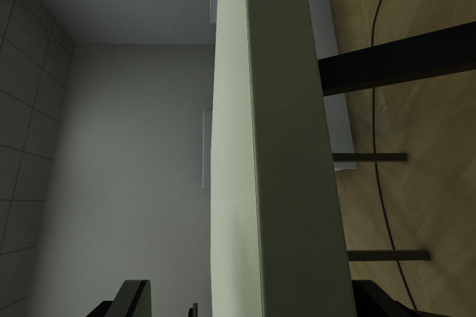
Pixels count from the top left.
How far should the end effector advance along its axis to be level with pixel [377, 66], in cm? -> 8.8 cm
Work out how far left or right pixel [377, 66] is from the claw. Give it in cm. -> right by 10.0 cm
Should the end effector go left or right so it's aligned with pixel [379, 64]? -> right
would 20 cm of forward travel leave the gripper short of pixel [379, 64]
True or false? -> false
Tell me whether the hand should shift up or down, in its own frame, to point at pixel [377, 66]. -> up
